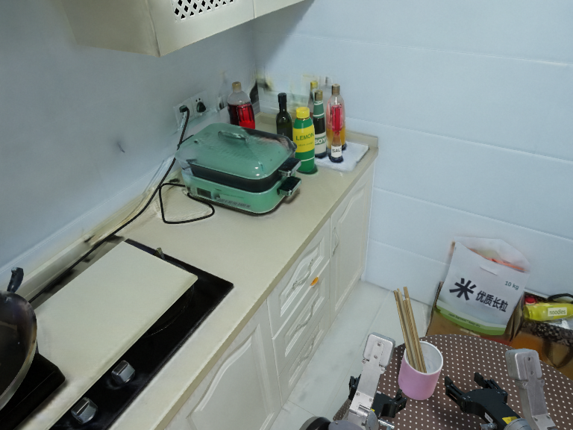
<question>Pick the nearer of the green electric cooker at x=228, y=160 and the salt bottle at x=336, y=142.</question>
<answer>The green electric cooker</answer>
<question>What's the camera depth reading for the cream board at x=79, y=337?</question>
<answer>Roughly 0.90 meters</answer>
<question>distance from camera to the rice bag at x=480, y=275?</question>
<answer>Roughly 1.53 meters</answer>
